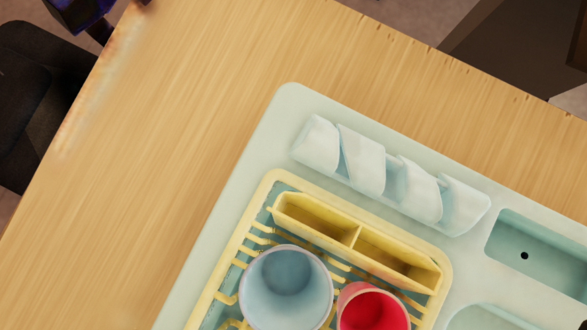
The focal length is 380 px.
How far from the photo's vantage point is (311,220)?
26.9 cm

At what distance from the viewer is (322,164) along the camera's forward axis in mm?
228

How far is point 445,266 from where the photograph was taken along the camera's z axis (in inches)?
8.95

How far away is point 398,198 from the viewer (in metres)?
0.232

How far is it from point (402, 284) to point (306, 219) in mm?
77

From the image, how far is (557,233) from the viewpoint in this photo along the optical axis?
0.236 metres

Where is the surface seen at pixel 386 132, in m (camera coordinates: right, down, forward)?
(0.060, -0.021, 0.242)

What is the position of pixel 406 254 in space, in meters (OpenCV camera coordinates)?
(0.073, 0.057, 0.241)

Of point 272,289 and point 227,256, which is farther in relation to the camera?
point 272,289

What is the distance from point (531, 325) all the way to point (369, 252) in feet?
0.356

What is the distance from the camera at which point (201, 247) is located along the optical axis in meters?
0.234

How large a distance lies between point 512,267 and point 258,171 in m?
0.196

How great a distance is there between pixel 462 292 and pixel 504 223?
0.073 m

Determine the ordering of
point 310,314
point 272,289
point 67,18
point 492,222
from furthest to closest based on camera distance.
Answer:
point 67,18
point 272,289
point 492,222
point 310,314

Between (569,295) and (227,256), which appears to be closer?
(227,256)

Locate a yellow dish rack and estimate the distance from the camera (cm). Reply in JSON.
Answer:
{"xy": [337, 217], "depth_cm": 24.0}

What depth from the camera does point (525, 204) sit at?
238 millimetres

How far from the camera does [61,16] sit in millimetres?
278

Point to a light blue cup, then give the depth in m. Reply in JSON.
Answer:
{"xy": [293, 289], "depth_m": 0.261}

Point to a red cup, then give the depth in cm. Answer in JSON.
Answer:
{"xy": [368, 321], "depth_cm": 25.9}
